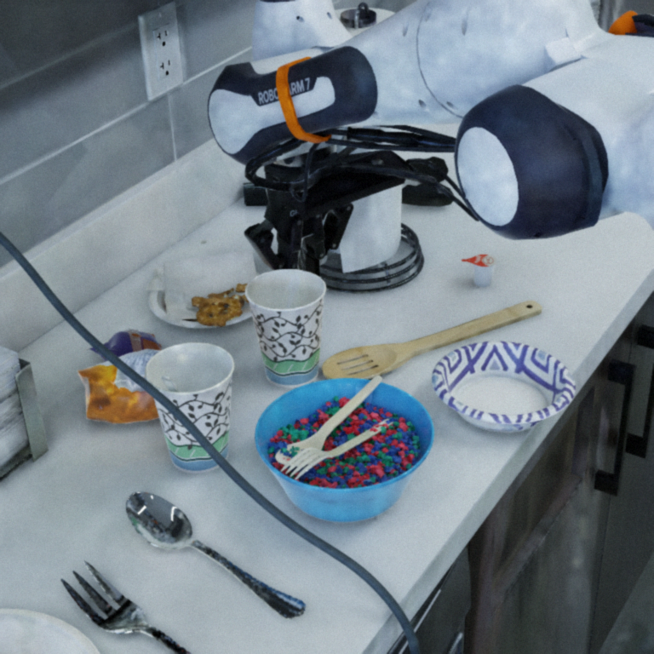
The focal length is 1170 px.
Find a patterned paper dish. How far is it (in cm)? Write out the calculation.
Position in the image: (484, 377)
Edge pixels: (433, 387), (575, 387)
Size in the image = 575 - 433 = 142 px
Actual size: about 15.0 cm
Depth = focal length * actual size / size in the image = 1170 * 15.0 / 142 = 123.6 cm
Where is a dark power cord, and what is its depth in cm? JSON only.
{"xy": [244, 484], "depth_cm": 105.7}
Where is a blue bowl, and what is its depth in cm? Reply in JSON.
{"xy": [293, 406], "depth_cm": 120.1}
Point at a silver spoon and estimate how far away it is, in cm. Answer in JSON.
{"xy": [158, 530], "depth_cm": 112.0}
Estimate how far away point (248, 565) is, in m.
1.084
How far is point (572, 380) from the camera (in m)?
1.254
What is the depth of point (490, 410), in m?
1.266
